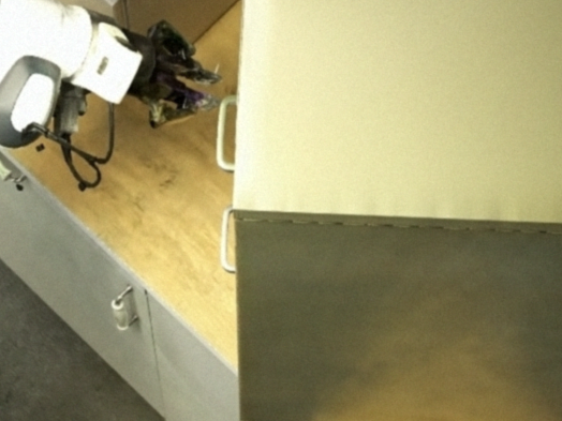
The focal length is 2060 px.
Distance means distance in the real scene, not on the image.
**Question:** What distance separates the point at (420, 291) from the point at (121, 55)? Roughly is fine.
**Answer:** Approximately 0.4 metres.

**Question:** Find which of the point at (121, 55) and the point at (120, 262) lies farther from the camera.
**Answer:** The point at (120, 262) is further away.

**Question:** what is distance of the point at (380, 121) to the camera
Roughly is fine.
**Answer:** It's 2.1 metres away.

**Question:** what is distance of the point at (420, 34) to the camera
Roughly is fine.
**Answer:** Roughly 2.1 metres from the viewpoint.

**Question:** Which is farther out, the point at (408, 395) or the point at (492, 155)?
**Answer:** I'd go with the point at (408, 395).

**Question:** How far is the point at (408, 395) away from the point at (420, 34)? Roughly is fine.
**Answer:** I get 0.6 metres.

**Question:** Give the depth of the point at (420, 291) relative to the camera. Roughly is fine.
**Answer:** 2.2 metres, roughly.

